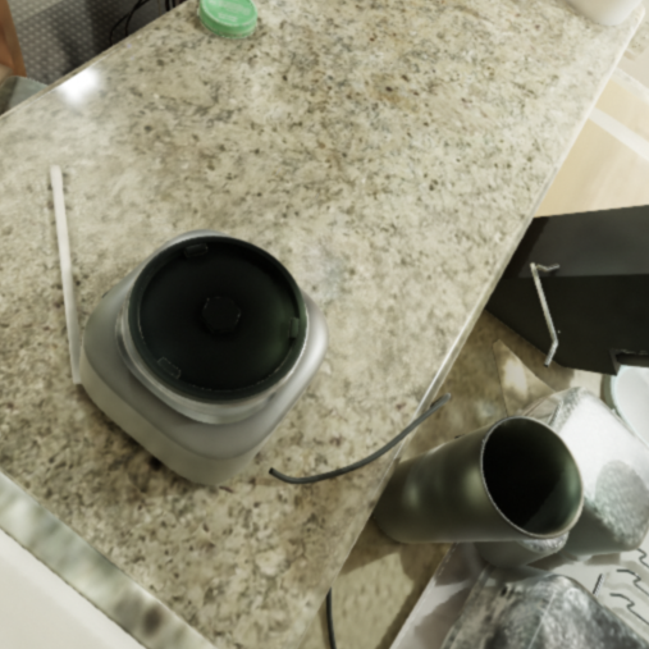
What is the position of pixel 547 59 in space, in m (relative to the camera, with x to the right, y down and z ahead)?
(0.333, -0.398, 0.811)

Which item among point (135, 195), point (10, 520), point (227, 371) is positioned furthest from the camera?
point (135, 195)

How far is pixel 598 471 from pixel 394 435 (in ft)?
0.77

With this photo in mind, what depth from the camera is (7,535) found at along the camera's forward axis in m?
0.29

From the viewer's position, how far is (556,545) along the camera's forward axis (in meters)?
0.54

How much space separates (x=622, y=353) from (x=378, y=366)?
34.5cm

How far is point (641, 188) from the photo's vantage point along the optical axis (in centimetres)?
89.4

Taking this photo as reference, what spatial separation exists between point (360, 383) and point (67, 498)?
10.24 inches

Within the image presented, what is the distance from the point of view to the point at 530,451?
1.503 feet

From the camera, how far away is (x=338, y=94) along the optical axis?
2.137 feet

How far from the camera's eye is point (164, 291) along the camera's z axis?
36.5 cm

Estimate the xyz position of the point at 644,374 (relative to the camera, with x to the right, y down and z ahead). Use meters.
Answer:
(0.435, 0.067, 0.769)

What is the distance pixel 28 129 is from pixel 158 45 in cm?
18.6

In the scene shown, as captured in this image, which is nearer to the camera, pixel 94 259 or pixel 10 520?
pixel 10 520

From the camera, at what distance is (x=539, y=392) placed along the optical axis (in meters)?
0.68

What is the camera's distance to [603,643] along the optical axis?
0.50 meters

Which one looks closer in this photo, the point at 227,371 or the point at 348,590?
the point at 227,371
